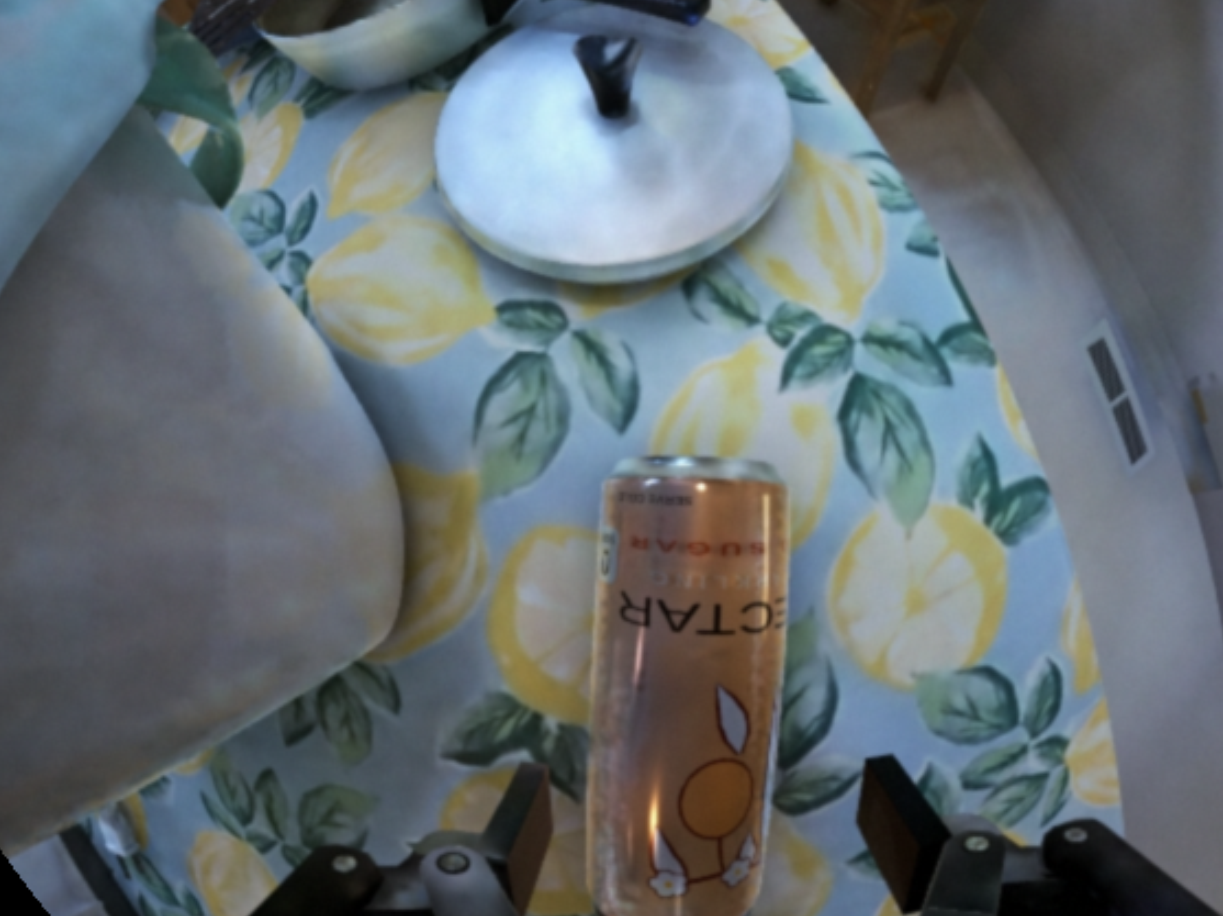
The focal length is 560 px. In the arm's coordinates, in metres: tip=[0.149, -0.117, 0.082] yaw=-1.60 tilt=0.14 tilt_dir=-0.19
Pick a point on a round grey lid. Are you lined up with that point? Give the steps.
Round grey lid: pixel (651, 150)
Spot straight below the gripper: (703, 776)
Error right in the image ~ -0.015 m
Error up in the image ~ 0.207 m
Image right, in the arm's axes = (cos(yaw), sin(yaw)) = (cos(-1.60), sin(-1.60)) = (-0.029, -1.000)
Image up, in the arm's axes = (-sin(yaw), cos(yaw)) = (1.000, -0.029)
Move = error right * image right + error up * image up = -0.015 * (-0.029, -1.000) + 0.207 * (1.000, -0.029) = (0.207, 0.009) m
Goal = tip + move = (0.149, -0.117) + (0.207, 0.009) = (0.356, -0.108) m
Length of the move = sqrt(0.207**2 + 0.009**2) = 0.207 m
Lined up (within 0.02 m)? 0.207 >= 0.02, so no
